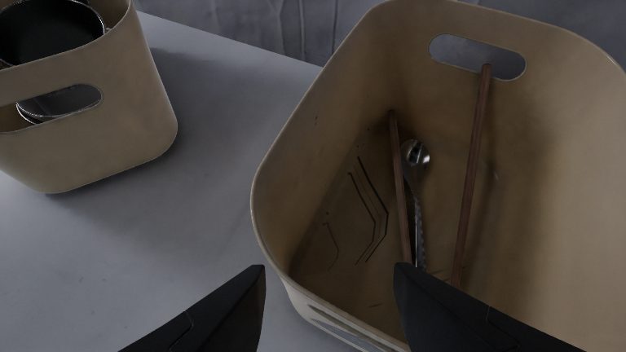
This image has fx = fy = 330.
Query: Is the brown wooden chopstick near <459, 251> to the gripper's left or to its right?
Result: right
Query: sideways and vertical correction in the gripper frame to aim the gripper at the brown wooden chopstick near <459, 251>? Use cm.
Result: right by 10.9; down by 5.8
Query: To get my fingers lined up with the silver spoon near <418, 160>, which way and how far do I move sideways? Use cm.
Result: right by 10.6
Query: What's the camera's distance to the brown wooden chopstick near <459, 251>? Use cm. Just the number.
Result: 25.4
